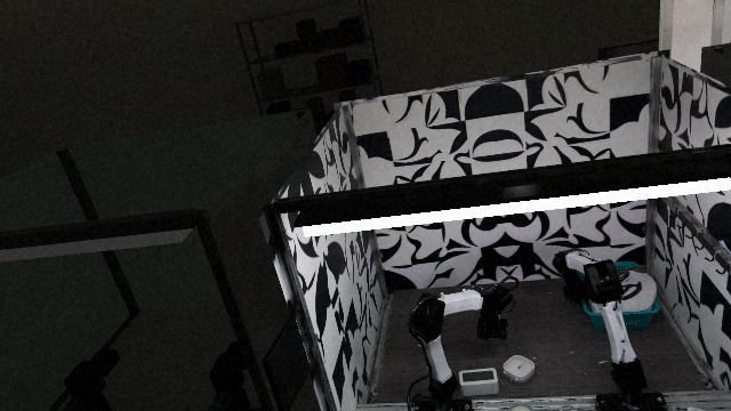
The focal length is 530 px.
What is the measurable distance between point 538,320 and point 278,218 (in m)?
1.352

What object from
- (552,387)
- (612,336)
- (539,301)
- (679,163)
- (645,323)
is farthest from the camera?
(539,301)

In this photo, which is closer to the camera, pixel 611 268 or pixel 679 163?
pixel 679 163

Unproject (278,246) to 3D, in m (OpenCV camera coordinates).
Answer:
(-0.221, 0.102, 1.347)

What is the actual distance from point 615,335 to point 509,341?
19.06 inches

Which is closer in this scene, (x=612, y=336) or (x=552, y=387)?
(x=612, y=336)

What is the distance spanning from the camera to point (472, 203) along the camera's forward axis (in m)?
1.197

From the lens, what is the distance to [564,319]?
85.48 inches

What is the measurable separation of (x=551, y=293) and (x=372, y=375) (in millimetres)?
859

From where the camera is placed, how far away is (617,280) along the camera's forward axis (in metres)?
1.723

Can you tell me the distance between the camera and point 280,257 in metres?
1.359

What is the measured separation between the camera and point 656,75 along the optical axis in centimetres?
201.7

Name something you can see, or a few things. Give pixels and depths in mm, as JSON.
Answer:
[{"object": "white square clock", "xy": [519, 370], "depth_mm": 1910}, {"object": "teal plastic basket", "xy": [649, 313], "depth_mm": 1957}, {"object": "white digital timer", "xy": [489, 379], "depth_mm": 1879}]

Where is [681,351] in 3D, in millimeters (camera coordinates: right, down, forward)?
(1126, 519, 1900)

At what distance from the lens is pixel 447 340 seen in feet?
7.183

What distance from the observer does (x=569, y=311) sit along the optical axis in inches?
87.03

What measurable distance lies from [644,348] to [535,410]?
50.3 cm

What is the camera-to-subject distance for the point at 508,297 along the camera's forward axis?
186.2 centimetres
